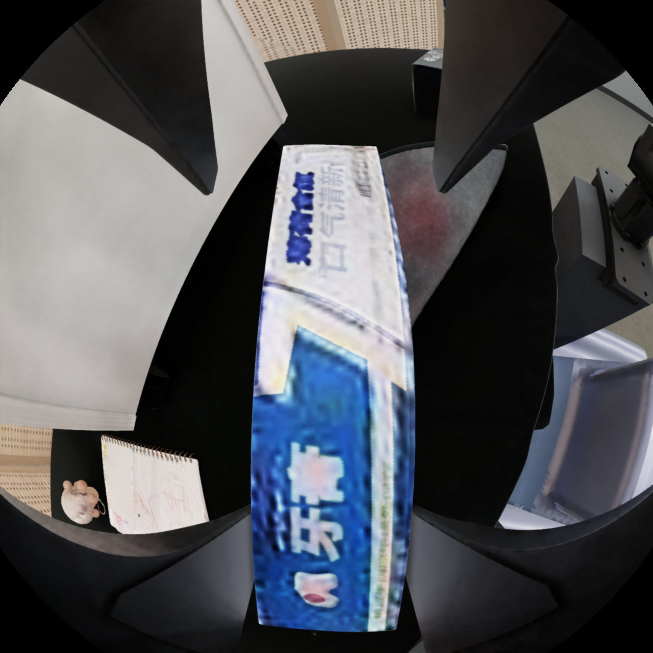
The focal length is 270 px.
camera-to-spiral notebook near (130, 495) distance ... 24.4 centimeters
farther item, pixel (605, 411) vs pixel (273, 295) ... pixel (605, 411)
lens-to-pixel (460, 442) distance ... 18.9 centimeters
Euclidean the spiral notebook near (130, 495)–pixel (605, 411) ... 61.8 centimeters
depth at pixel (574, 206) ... 22.0 centimeters
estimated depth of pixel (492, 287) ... 21.5 centimeters
